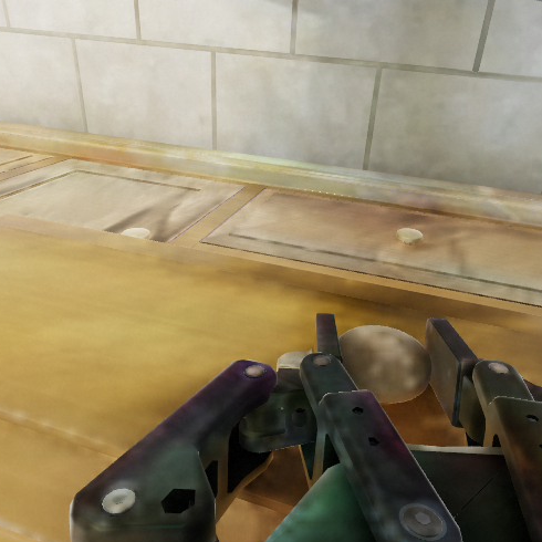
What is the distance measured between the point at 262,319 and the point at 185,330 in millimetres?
34

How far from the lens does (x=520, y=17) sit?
2.066ft

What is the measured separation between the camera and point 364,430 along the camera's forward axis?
8.5cm

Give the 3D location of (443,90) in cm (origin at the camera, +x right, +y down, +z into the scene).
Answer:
(28.7, -30.1, 71.0)

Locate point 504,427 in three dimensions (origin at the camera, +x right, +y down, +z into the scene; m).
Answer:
(0.048, 0.032, 0.088)

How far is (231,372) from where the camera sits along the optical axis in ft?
0.381

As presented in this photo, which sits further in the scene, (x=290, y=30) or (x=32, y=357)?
(x=290, y=30)

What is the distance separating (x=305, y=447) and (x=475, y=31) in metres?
0.749

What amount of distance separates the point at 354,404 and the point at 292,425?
1.18 inches

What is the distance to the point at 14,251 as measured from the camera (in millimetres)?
254

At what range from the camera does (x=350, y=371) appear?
0.148 m

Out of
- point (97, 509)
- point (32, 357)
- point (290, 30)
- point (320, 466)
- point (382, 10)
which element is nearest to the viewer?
point (97, 509)

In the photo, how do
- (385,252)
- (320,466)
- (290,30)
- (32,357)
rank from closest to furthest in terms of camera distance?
1. (320,466)
2. (32,357)
3. (385,252)
4. (290,30)

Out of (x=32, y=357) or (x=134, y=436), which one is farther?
(x=32, y=357)

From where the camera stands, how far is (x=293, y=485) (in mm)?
131

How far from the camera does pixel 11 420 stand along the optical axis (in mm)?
154

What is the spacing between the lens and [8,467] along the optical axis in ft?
0.464

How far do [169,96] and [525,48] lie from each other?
0.641 m

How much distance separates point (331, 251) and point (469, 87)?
390mm

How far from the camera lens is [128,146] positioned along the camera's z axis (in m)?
0.907

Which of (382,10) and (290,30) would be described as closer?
(382,10)

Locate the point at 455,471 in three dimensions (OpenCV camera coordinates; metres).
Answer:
(0.036, 0.039, 0.085)

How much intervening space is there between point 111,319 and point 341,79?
69.1 centimetres
